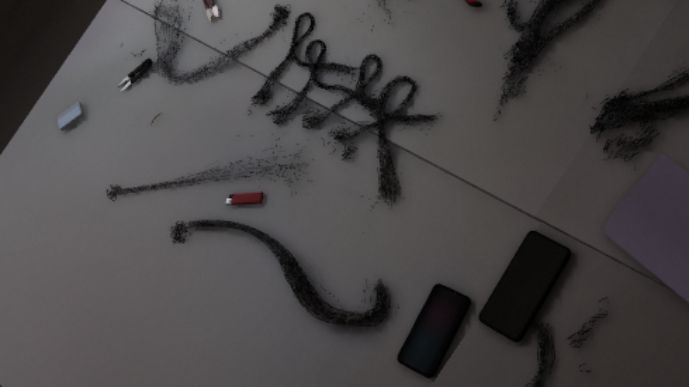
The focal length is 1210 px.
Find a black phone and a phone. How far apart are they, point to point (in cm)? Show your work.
Black phone: pixel (506, 299), depth ~ 180.6 cm
Phone: pixel (438, 327), depth ~ 185.1 cm
Gap across the image ~ 11.2 cm
Depth gap = 185.1 - 180.6 = 4.5 cm
Straight-line distance = sqrt(gap across the image**2 + depth gap**2) = sqrt(11.2**2 + 4.5**2) = 12.1 cm
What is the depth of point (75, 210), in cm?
238.5
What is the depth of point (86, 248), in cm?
231.8
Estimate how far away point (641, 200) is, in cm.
175.8
